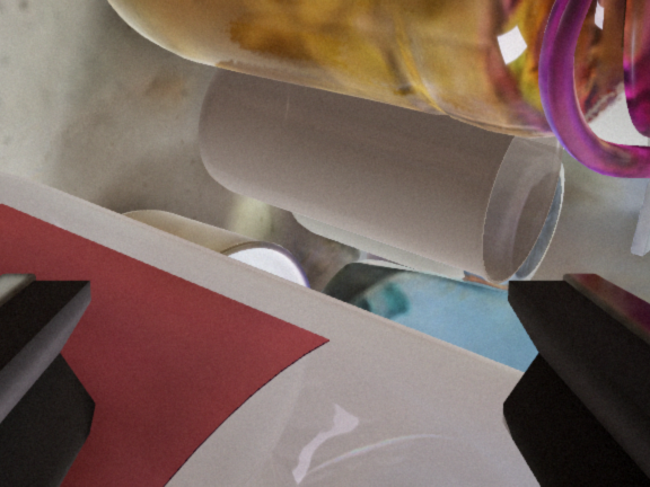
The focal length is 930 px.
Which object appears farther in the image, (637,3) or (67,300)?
(637,3)

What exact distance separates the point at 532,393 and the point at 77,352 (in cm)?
6.5

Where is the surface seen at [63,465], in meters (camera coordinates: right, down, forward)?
(-0.031, 0.026, 0.108)

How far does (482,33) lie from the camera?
0.227 meters

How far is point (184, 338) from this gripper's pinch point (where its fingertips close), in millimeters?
18

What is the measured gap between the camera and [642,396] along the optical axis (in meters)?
0.080

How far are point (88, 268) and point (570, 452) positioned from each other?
3.39 inches

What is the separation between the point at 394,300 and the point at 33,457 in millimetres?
312

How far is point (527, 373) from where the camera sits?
0.126 metres

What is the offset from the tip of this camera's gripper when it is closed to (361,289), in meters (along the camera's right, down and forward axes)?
(0.020, 0.006, 0.284)

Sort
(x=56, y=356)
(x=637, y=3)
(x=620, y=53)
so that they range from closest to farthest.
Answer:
1. (x=56, y=356)
2. (x=637, y=3)
3. (x=620, y=53)

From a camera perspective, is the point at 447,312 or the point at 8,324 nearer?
the point at 8,324

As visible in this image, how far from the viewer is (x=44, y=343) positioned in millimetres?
100

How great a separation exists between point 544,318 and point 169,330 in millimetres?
58

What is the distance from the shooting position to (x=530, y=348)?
0.388 meters

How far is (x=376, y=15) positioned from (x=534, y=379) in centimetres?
14.4

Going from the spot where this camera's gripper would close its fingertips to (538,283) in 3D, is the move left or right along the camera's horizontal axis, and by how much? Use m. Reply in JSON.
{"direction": "right", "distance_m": 0.032}

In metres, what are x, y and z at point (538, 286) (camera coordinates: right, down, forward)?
(0.028, 0.006, 0.121)

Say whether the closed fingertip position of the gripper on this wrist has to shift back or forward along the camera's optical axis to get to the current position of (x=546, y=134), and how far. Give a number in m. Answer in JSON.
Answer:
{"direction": "forward", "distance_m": 0.142}

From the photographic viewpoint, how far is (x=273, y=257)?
14.72 inches

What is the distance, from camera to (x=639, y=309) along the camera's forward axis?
10.6 cm

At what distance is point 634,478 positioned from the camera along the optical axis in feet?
0.293

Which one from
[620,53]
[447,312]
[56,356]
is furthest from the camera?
[447,312]

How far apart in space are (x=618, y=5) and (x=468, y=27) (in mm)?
36

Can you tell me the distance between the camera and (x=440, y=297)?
15.79 inches

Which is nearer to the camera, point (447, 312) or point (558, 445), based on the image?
point (558, 445)

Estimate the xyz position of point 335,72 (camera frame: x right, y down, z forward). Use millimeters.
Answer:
(3, -51, 278)
